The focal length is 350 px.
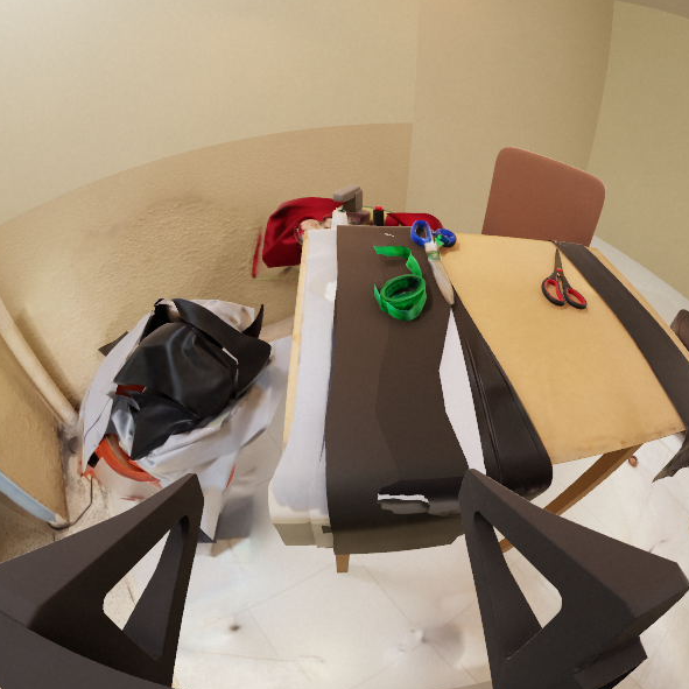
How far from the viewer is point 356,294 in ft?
1.552

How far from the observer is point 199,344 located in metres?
0.873

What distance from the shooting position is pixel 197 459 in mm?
809

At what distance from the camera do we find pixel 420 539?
1.077 feet

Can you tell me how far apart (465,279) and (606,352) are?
0.248m

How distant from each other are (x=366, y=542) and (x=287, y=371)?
2.451 feet

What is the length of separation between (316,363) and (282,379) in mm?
633

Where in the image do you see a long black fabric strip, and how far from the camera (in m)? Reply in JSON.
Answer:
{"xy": [374, 359], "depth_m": 0.385}

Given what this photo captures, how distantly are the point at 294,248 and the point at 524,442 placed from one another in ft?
3.308

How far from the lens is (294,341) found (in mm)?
419

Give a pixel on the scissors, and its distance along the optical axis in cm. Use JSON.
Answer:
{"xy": [556, 271], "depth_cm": 55.1}

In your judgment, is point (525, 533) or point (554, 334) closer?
point (525, 533)

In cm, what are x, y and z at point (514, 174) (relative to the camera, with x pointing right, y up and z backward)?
(71.5, 71.5, -123.8)

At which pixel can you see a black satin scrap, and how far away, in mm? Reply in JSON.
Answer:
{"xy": [192, 372], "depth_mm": 850}

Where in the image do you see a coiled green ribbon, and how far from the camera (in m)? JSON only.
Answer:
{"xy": [395, 307], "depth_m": 0.437}

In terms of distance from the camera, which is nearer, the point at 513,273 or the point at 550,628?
the point at 550,628

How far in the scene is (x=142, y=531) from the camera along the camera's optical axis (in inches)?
2.65

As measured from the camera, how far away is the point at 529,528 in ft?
0.214

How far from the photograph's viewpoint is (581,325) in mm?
450

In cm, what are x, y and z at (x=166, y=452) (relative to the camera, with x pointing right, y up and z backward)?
(-45.0, -27.3, -78.0)

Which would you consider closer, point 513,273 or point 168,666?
point 168,666
